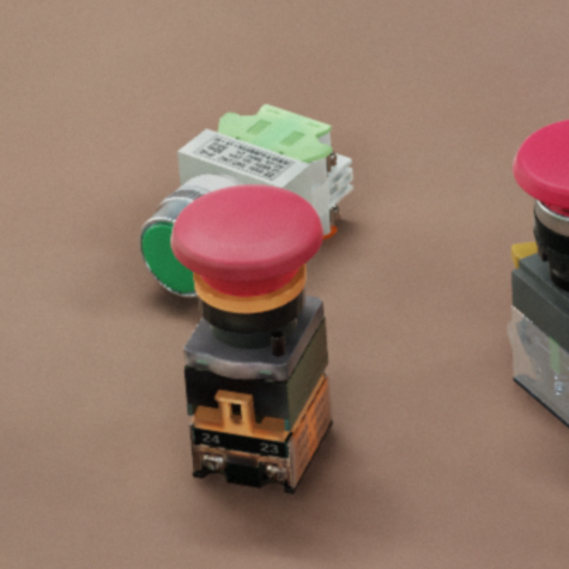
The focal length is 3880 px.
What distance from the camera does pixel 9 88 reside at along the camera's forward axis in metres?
1.187

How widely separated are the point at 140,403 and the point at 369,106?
158 millimetres

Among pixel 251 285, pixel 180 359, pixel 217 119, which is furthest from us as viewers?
pixel 217 119

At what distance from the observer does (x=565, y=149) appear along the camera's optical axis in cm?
99.8

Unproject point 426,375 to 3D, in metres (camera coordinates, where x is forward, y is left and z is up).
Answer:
(1.054, -0.038, -0.025)

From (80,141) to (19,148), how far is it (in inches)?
0.73

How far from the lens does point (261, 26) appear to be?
1209 mm

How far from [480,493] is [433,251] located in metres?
0.113

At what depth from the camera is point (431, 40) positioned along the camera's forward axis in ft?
3.924

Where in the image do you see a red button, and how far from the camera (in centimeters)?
(242, 289), 98.4 centimeters

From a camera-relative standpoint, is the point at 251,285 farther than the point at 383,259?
No

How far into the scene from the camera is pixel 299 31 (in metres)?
1.205

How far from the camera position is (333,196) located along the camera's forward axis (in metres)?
1.107

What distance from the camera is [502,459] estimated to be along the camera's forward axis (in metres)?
1.021

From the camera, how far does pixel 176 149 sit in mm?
1153

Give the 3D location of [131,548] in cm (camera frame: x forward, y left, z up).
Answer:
(99.9, 3.9, -6.8)

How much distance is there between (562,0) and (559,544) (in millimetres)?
270

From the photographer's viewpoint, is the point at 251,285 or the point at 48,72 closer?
the point at 251,285
